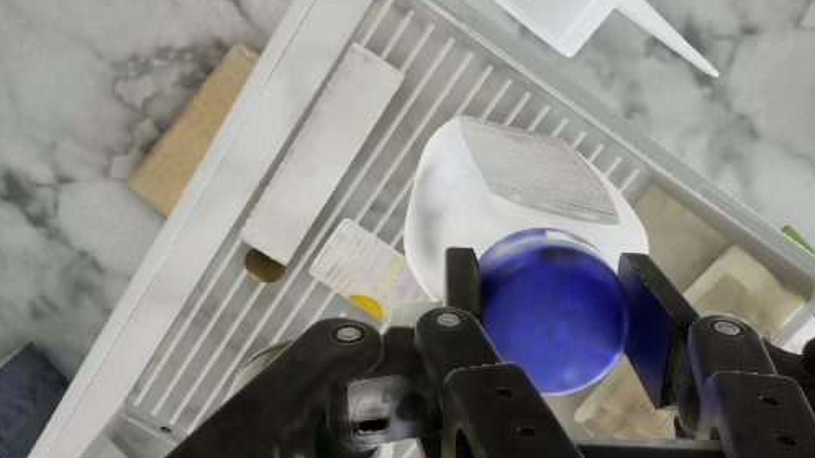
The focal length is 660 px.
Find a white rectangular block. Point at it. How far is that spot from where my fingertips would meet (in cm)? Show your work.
Where the fingertips would meet: pixel (542, 282), depth ≈ 17.1 cm
White rectangular block: pixel (277, 220), depth ≈ 27.7 cm
Forward = object depth − fingertip depth = 27.7 − 17.1 = 10.6 cm
Right of the fingertips ≈ -9.0 cm
Down from the fingertips ≈ -1.5 cm
Total distance = √(forward² + right² + down²) = √(10.6² + (-9.0)² + (-1.5)²) = 14.0 cm
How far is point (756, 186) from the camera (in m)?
0.289
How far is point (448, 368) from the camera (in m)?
0.108
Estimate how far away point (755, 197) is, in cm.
29.1
